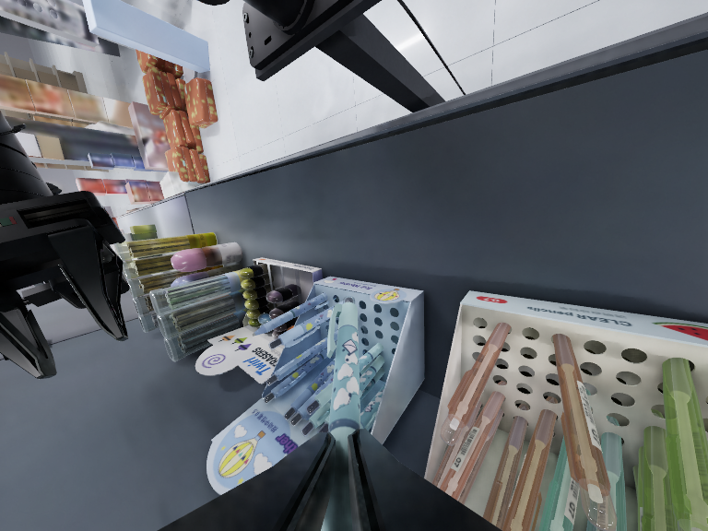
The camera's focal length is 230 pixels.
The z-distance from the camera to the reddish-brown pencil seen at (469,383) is 5.8 in.
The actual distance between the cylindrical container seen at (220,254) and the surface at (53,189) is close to 11.4 in.
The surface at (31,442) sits 10.7 in from the camera.
